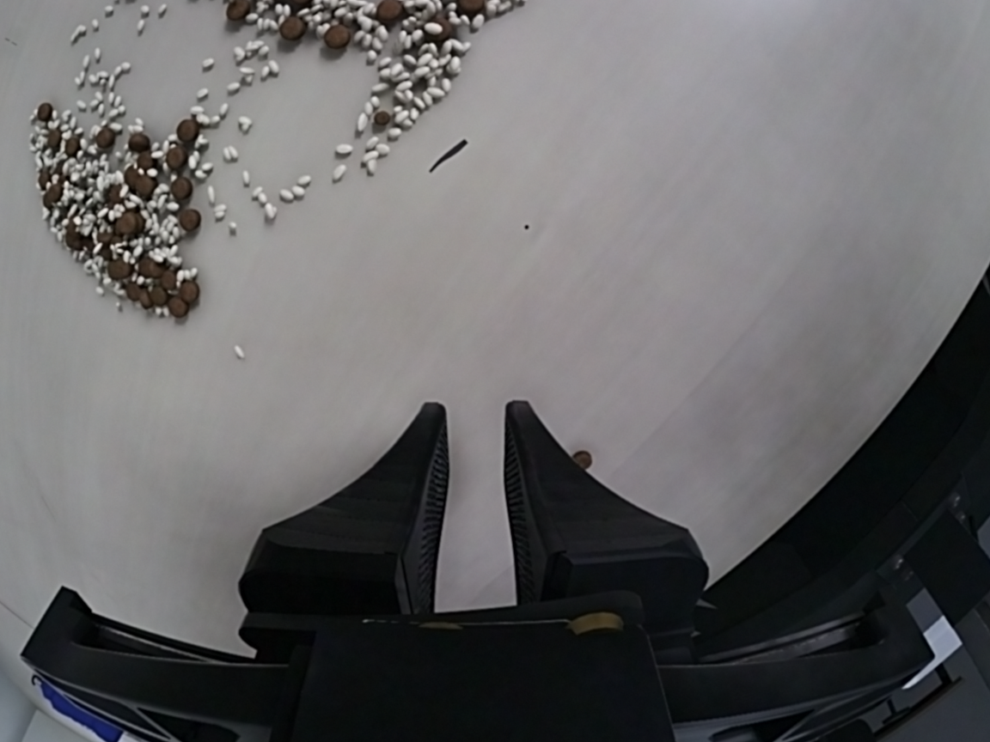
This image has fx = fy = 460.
Which is in closer range of the fingertips, the point at (291, 74) or the point at (458, 357)?
Answer:
the point at (458, 357)
Which way should the end effector shift to line up with the point at (235, 518), left or right?
Answer:
left
In the approach direction, what's the distance between the fingertips and the point at (235, 518)?
Answer:
approx. 1.1 inches
